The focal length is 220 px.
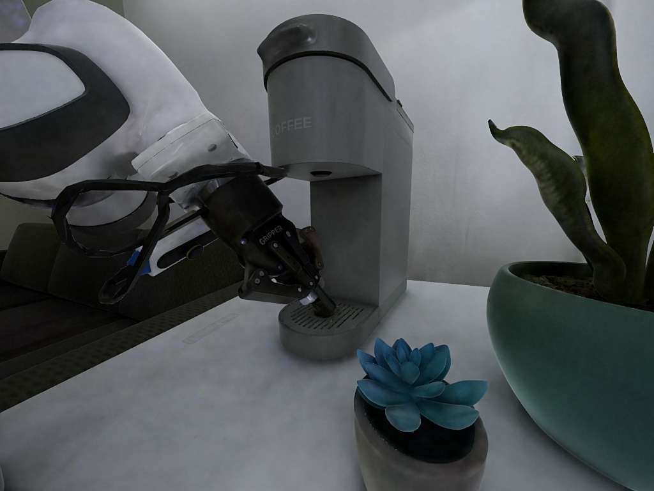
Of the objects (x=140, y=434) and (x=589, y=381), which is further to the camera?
(x=140, y=434)

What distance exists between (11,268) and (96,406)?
1.778 metres

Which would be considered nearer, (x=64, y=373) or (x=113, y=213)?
(x=113, y=213)

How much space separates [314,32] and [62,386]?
0.372m

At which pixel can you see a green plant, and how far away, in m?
(596, 411), 0.107 m

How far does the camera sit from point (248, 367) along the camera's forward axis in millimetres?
215

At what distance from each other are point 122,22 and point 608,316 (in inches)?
15.26

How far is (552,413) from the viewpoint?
5.02 inches

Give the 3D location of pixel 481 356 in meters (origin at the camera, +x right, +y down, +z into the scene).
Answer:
(0.161, 0.116, 0.228)

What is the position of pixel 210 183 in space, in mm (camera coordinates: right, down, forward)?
(-107, -56, 200)

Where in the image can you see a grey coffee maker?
(308,92)

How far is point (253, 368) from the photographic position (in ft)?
0.703

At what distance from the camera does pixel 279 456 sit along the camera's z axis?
0.137m

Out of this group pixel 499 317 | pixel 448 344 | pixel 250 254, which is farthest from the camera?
pixel 448 344

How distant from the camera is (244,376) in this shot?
204 mm

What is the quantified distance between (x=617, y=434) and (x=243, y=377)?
24.0cm

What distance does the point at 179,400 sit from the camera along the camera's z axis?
7.04 inches

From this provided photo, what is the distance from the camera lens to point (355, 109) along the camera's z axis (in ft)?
0.639

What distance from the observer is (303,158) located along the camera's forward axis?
0.192 m

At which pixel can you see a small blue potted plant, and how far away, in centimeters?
(422,421), 10.3 centimeters
